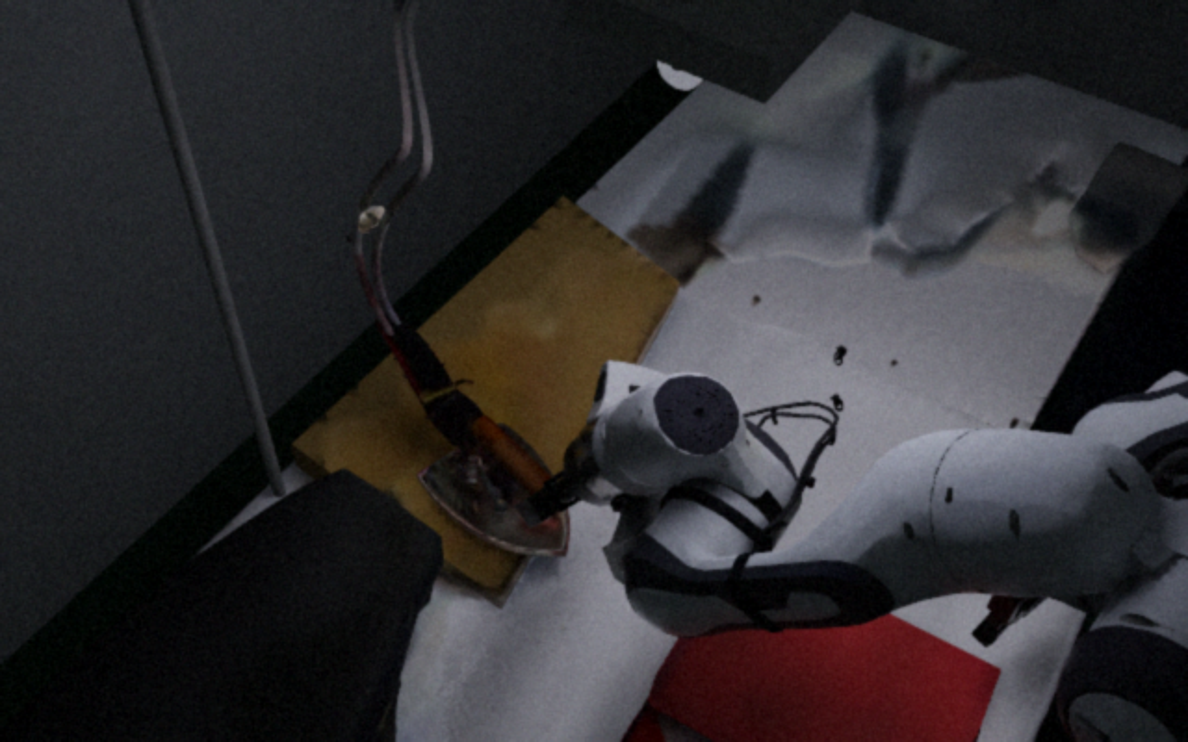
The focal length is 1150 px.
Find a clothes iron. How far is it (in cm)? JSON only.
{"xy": [496, 464], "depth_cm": 138.2}
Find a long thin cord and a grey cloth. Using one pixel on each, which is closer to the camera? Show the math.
Long thin cord: pixel (364, 223), depth ~ 111.7 cm
Grey cloth: pixel (1142, 204), depth ~ 183.7 cm
Depths: 111.7 < 183.7
Answer: long thin cord
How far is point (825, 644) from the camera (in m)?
1.300
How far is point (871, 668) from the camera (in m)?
1.283
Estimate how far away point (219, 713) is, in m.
1.008
